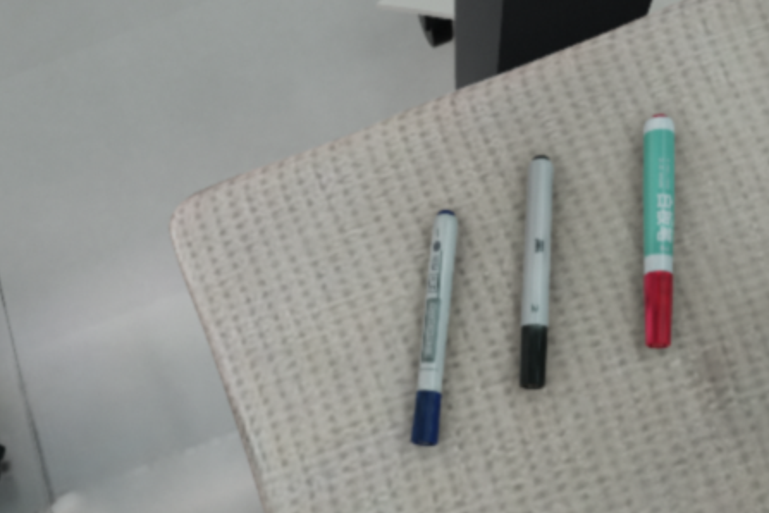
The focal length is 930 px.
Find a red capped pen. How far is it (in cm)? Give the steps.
Position in the image: (656, 162)
Opposite edges: (658, 113), (658, 270)
Span in pixels = 270 - 113 = 157 px
Real span: about 9.8 cm
Depth = focal length * real span / span in pixels = 930 * 9.8 / 157 = 58.1 cm
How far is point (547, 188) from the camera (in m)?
0.56
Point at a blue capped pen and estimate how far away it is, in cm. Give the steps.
Position in the image: (439, 305)
Opposite edges: (428, 390), (446, 210)
Span in pixels = sqrt((446 - 428)^2 + (390 - 210)^2) = 181 px
Real span: about 11.1 cm
Depth = focal length * real span / span in pixels = 930 * 11.1 / 181 = 57.0 cm
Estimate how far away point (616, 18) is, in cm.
83.8
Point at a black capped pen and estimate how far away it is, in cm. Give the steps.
Position in the image: (535, 198)
Opposite edges: (534, 323), (540, 155)
Span in pixels = sqrt((540 - 534)^2 + (323 - 155)^2) = 168 px
Real span: about 10.5 cm
Depth = focal length * real span / span in pixels = 930 * 10.5 / 168 = 58.1 cm
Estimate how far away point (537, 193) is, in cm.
55.8
